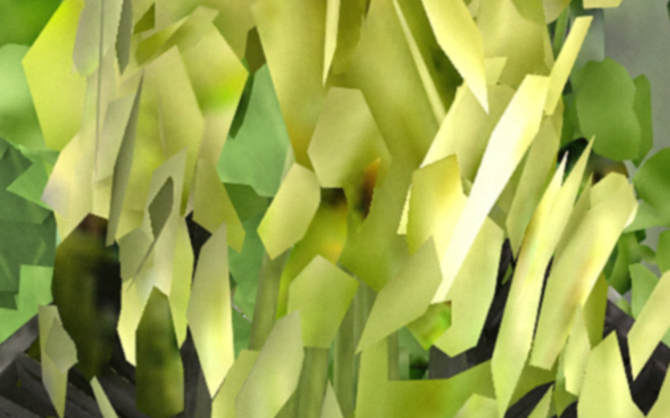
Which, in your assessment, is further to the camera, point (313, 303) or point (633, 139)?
point (633, 139)

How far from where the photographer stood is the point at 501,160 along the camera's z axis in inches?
3.30

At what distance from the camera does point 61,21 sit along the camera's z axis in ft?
0.295

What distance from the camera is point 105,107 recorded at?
84 millimetres

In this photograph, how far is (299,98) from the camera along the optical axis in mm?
90

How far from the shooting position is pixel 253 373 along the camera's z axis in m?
0.077

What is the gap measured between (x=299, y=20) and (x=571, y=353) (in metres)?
0.034

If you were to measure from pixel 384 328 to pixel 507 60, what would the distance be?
24 millimetres

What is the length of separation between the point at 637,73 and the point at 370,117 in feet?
0.418

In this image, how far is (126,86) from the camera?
85mm

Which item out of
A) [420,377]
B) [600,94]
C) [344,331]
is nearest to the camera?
[344,331]

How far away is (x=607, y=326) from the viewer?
95 millimetres

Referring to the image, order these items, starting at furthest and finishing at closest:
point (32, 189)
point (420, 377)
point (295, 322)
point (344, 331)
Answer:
point (32, 189) > point (420, 377) > point (344, 331) > point (295, 322)

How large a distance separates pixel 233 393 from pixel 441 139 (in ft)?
0.084

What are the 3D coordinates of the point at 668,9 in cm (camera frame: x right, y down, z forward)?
(5.3, -3.2, 17.6)

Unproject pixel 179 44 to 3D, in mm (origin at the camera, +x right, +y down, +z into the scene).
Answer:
(-13, -14, 89)

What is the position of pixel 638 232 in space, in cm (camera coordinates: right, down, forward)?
(5.1, 0.4, 18.4)

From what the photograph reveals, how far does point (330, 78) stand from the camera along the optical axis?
92 mm

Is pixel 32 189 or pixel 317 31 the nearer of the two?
pixel 317 31

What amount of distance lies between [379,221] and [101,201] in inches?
0.95

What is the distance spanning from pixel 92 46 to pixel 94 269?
1.7 cm

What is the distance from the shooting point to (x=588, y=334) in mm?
84

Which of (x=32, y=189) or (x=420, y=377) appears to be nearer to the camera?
(x=420, y=377)
